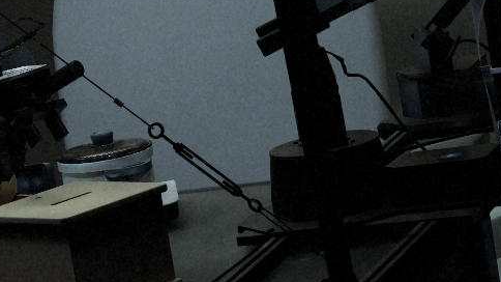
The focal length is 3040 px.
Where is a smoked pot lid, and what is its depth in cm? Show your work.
Location: (105, 151)
Opposite edges: (61, 153), (141, 137)
Apparent span = sqrt((141 - 61)**2 + (153 - 137)**2) = 82 px
Physical span ~ 9.7 cm
Distance from the camera = focal length * physical span / apparent span = 3040 * 9.7 / 82 = 359.6 cm
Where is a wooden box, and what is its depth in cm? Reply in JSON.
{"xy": [48, 259], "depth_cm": 315.1}
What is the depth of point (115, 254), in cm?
316.3
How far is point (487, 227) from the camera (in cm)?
354.1
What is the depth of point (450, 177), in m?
3.278
